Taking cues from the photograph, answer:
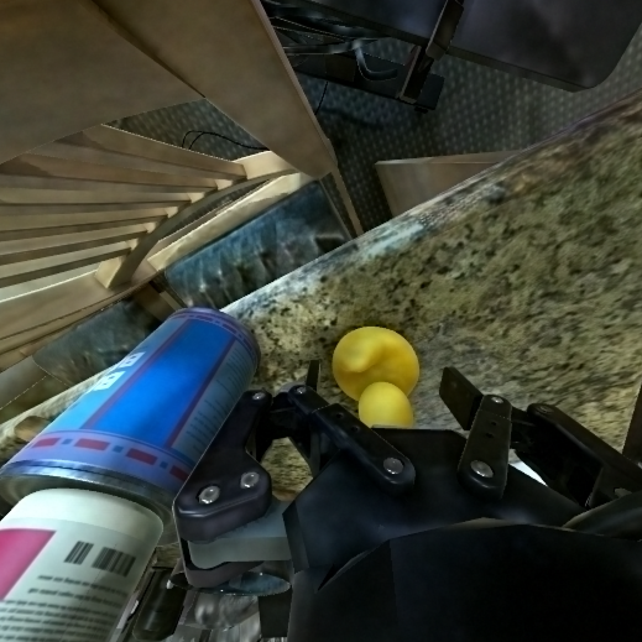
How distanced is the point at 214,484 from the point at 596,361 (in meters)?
0.273

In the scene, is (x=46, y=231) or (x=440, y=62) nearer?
(x=46, y=231)

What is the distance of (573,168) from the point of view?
11.8 cm

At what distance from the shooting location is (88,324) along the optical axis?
25.59 inches

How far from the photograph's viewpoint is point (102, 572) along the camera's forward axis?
0.077 meters

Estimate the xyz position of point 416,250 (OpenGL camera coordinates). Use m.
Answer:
(0.060, 0.040, -0.145)

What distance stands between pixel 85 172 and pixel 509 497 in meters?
0.295

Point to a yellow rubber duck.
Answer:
[392, 365]

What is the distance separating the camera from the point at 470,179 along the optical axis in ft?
0.462

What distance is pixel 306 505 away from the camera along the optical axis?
0.061 m

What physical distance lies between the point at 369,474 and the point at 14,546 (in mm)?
108

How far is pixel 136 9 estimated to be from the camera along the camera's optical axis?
0.073m

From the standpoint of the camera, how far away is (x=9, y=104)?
0.313ft

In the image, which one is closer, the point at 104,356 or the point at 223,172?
the point at 223,172

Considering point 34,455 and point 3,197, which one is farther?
point 3,197

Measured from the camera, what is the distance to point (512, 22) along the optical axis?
0.250m

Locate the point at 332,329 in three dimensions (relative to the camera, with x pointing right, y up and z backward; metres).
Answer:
(0.011, -0.010, -0.180)

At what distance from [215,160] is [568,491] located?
1.195 ft
